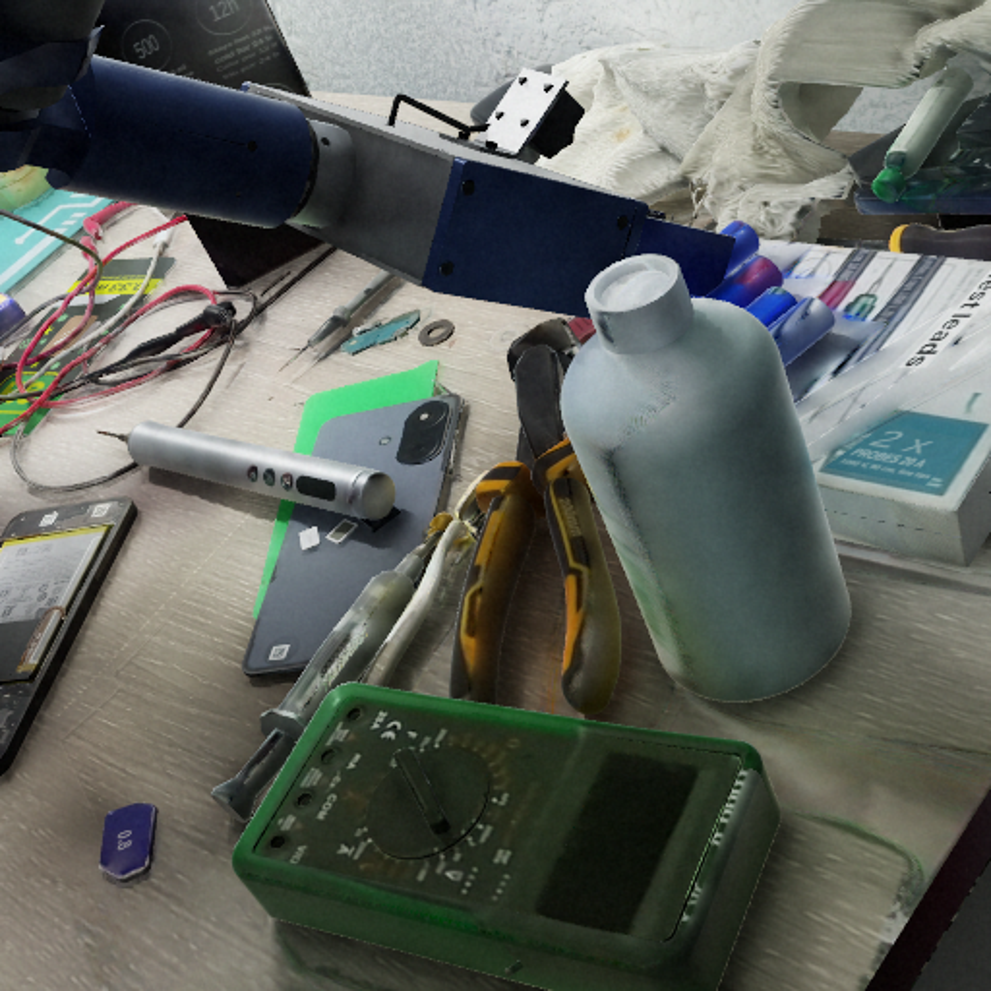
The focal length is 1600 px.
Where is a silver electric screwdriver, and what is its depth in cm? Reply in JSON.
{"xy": [275, 467], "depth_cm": 71.4}
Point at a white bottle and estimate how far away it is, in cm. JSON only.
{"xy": [699, 442], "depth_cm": 47.6}
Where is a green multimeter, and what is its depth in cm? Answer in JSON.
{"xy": [672, 866], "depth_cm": 47.4}
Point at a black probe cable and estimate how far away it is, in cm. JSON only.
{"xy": [211, 320], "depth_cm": 86.1}
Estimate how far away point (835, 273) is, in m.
0.667
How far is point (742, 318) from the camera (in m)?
0.494
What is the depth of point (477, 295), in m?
0.531
